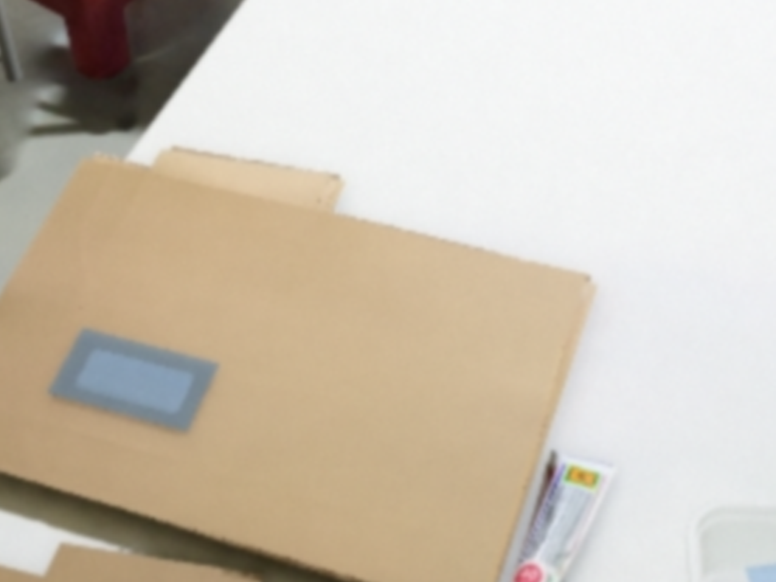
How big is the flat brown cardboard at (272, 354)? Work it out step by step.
True size ≈ 36.0 cm
Endpoints: (11, 276), (539, 435)
Size in the image = √((539 - 11)² + (435 - 276)²) = 551 px
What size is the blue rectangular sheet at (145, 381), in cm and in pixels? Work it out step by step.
True size ≈ 9.3 cm
Endpoints: (65, 360), (202, 397)
Size in the image = √((202 - 65)² + (397 - 360)²) = 142 px
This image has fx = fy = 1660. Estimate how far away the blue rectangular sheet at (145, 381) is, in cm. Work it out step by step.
Depth = focal length · true size / size in the image = 1660 · 9.3 / 142 = 108.7 cm
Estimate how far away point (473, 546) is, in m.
0.939
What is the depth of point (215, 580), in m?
0.950
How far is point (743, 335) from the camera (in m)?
1.046
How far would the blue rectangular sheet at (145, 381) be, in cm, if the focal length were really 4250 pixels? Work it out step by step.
Depth = focal length · true size / size in the image = 4250 · 9.3 / 142 = 278.3 cm
